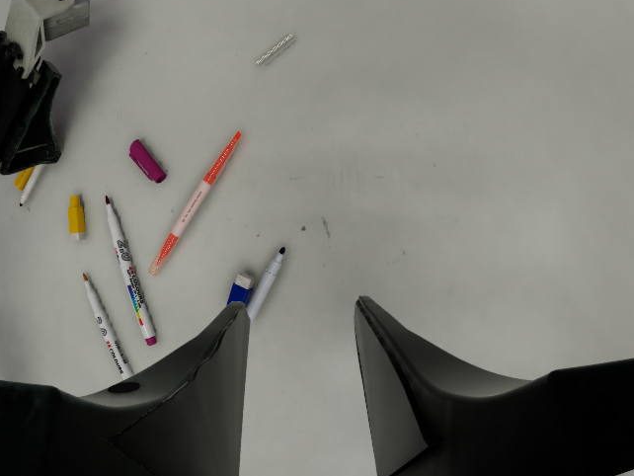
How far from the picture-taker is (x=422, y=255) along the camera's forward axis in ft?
0.916

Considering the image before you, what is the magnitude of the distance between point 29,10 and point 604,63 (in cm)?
41.1

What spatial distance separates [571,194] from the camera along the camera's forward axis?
0.251m

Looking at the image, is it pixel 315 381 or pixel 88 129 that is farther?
pixel 88 129

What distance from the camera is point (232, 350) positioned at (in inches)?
4.57

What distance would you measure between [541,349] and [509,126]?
158 millimetres

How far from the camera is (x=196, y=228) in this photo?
318 mm

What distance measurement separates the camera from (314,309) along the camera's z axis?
300 millimetres

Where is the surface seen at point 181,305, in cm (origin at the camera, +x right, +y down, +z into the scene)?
(-11.2, 5.5, 32.7)

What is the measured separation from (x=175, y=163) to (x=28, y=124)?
0.128 m

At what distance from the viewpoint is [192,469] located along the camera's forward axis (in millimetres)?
69

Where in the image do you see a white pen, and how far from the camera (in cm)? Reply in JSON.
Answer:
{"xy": [127, 266], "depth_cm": 32.7}

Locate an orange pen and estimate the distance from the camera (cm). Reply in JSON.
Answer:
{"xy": [200, 195], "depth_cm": 30.6}

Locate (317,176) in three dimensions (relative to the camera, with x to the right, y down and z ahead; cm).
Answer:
(0.0, -4.4, 29.3)

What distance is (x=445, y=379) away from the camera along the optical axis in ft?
0.231

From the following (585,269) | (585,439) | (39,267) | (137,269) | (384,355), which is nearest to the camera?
(585,439)

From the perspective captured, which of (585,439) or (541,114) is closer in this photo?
(585,439)

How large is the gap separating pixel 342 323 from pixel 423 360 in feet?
0.705

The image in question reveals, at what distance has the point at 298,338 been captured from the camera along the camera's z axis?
30.4cm
